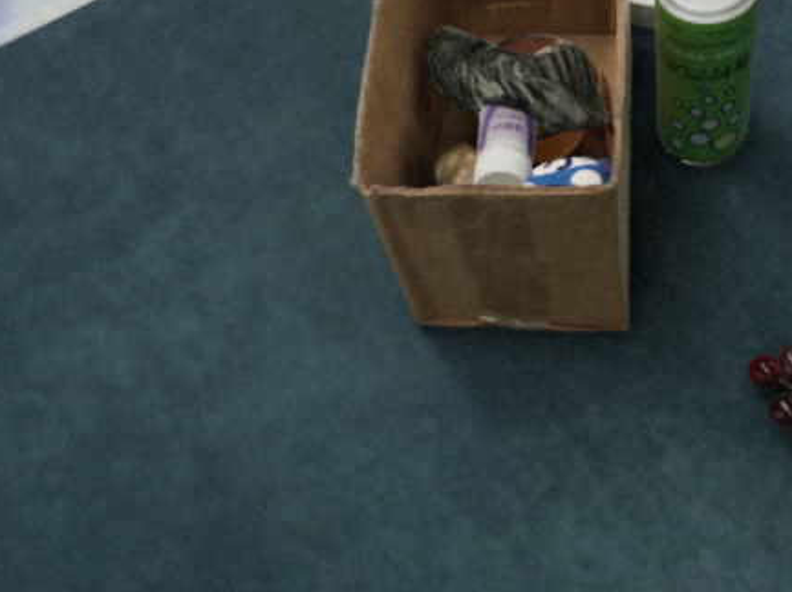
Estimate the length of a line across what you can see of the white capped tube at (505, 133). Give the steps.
True size ≈ 3.2 cm
Endpoints: (479, 131), (535, 137)
Size in pixels = sqrt((535 - 479)^2 + (137 - 131)^2) = 56 px
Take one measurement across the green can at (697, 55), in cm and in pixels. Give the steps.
True size ≈ 5.6 cm
Endpoints: (657, 55), (755, 55)
Size in pixels = 755 - 657 = 98 px
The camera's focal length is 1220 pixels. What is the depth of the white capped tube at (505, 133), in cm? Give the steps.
Depth = focal length * true size / size in pixels = 1220 * 3.2 / 56 = 69.7 cm
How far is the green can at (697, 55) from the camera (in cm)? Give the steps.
Depth = focal length * true size / size in pixels = 1220 * 5.6 / 98 = 69.7 cm
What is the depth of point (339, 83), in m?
0.847
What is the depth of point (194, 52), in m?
0.879
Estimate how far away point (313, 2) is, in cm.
88.6
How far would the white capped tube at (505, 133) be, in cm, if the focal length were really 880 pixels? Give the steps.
Depth = focal length * true size / size in pixels = 880 * 3.2 / 56 = 50.3 cm
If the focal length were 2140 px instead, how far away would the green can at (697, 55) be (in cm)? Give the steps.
Depth = focal length * true size / size in pixels = 2140 * 5.6 / 98 = 122.3 cm
